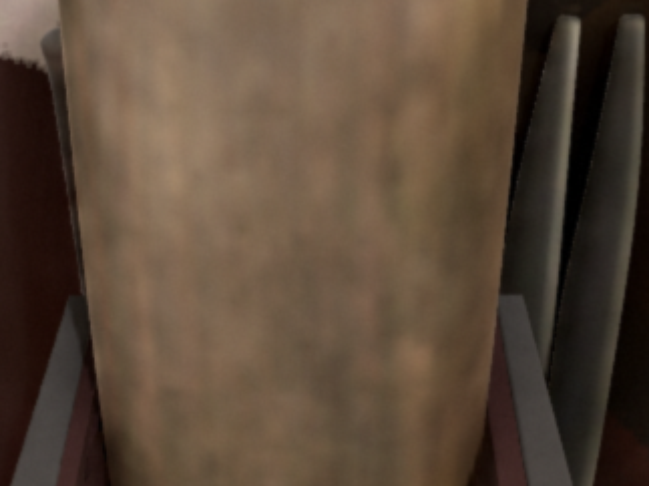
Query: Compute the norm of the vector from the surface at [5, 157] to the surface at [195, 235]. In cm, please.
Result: about 12.8 cm
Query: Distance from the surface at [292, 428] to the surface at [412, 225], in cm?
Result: about 2.6 cm
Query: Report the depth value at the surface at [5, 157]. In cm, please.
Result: about 21.8 cm
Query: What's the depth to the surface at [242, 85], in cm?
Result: about 9.4 cm
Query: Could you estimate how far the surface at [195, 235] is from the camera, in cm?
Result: about 10.2 cm
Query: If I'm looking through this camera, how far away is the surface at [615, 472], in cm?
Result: about 22.9 cm
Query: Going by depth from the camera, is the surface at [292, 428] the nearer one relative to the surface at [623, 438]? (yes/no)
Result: yes
